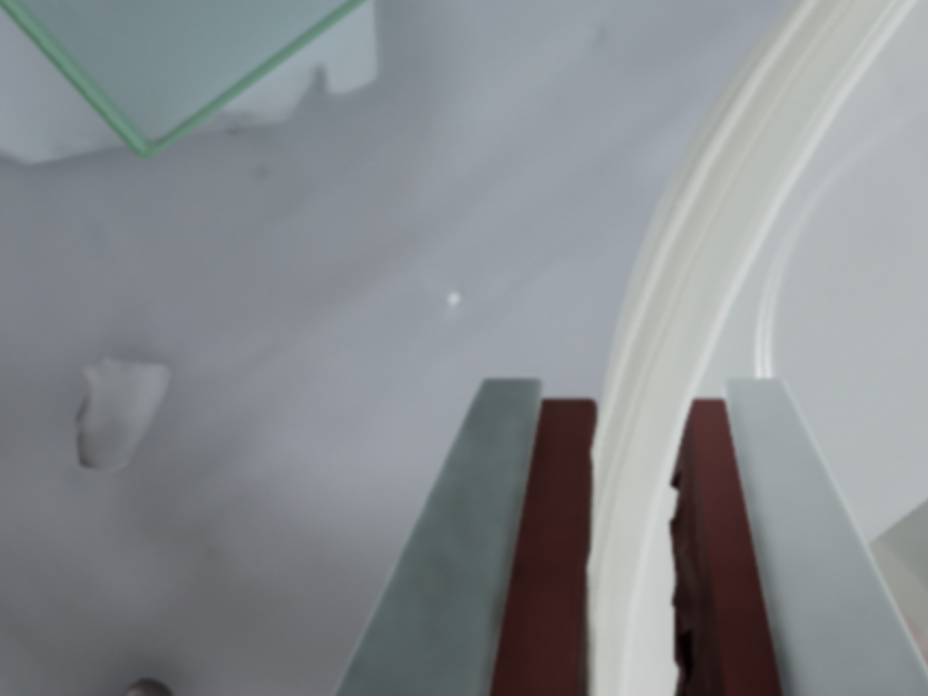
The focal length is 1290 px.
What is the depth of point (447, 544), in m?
0.053
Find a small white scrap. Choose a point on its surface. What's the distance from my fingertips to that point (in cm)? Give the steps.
Where the fingertips would meet: pixel (633, 563), depth ~ 7.5 cm
Small white scrap: pixel (104, 439), depth ~ 16.2 cm
Ahead = object depth - fingertip depth = 16.2 - 7.5 = 8.7 cm
Right of the fingertips ~ -6.5 cm
Down from the fingertips ~ -0.2 cm
Distance = sqrt(ahead**2 + right**2 + down**2) = sqrt(8.7**2 + (-6.5)**2 + (-0.2)**2) = 10.9 cm
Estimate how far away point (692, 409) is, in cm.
6.9
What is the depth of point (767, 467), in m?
0.060
